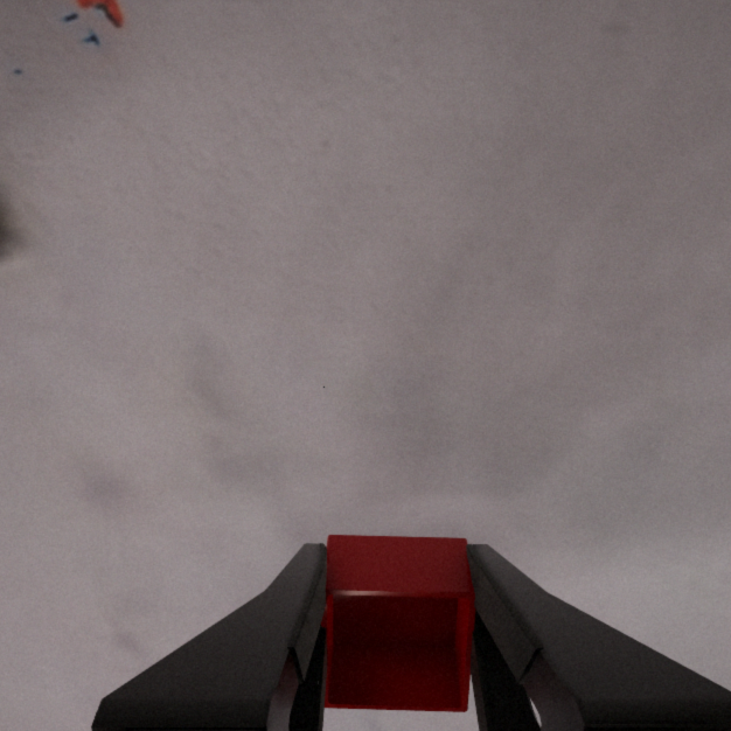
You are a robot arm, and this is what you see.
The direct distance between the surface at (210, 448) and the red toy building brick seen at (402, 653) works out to 6.8 cm.
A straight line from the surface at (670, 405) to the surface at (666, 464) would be 1.7 cm long.
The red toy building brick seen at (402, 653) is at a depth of 17.6 cm.
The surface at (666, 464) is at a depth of 18.9 cm.
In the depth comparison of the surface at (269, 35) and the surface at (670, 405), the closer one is the surface at (269, 35).
